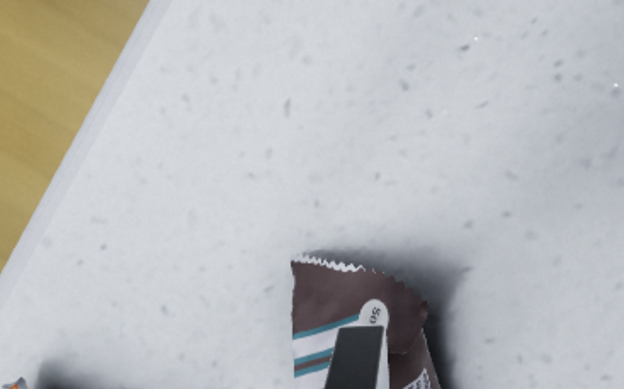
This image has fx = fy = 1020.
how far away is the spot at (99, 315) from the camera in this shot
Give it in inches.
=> About 10.8 in.
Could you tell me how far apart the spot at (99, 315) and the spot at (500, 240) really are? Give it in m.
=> About 0.106 m.
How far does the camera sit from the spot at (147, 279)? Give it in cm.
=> About 26.9 cm.
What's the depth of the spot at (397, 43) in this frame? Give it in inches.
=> About 9.6 in.
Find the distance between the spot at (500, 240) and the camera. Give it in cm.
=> About 25.3 cm.
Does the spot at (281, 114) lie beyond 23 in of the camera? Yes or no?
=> No.
